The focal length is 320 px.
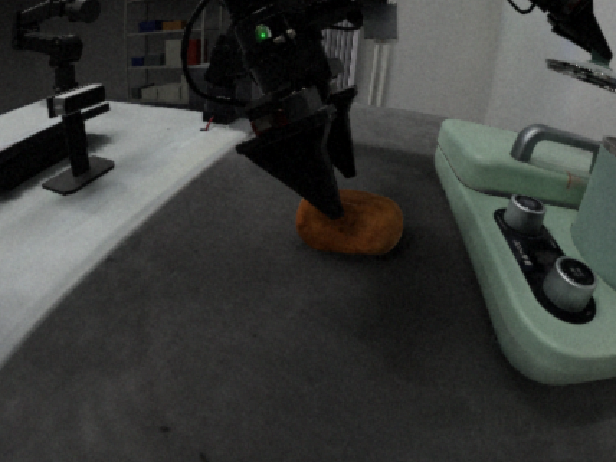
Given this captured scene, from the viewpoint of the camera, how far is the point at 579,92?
0.588 meters

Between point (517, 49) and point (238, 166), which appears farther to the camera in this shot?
point (517, 49)

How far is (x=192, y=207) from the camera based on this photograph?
1.062 ft

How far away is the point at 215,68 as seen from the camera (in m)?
0.499

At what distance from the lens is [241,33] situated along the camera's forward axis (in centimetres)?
19.2

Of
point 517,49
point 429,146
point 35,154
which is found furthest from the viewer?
point 517,49

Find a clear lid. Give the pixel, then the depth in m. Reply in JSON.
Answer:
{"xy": [602, 79], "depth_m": 0.215}

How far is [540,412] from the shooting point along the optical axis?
144 millimetres

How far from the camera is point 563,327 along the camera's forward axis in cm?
13.3

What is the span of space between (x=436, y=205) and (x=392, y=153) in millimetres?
171

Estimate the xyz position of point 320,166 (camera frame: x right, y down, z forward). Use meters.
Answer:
(0.007, -0.040, 0.195)

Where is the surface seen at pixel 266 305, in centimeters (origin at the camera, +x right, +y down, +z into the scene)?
(-2.9, 5.3, 22.4)

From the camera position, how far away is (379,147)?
0.523 m

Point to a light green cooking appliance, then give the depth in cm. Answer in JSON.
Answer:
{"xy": [551, 318], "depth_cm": 13.9}

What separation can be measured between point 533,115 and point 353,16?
1.029m

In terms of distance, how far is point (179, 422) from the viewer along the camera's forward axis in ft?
0.474

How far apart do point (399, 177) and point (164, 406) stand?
380 mm

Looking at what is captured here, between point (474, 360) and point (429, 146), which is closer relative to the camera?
point (474, 360)

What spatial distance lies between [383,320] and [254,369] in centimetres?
9.5
